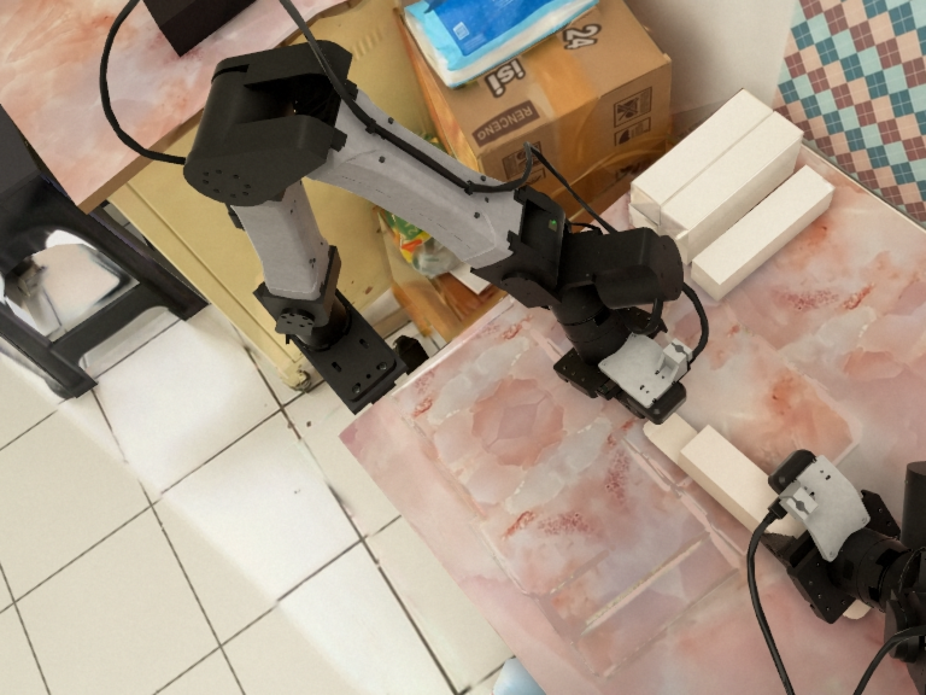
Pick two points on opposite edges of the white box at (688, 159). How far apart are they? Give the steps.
Physical size ≈ 17.1 cm
Opposite edges: (639, 209), (754, 95)
Size in the image = √((754 − 639)² + (209 − 95)²) = 162 px
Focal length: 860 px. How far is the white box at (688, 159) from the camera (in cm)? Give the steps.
Distance from the camera = focal length × physical size / size in the image = 860 × 17.1 / 162 = 90.8 cm
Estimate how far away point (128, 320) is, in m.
1.66
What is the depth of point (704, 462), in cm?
81.7
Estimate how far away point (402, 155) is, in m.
0.63
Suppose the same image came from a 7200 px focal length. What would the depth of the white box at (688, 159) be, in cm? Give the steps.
Distance from the camera = focal length × physical size / size in the image = 7200 × 17.1 / 162 = 760.0 cm
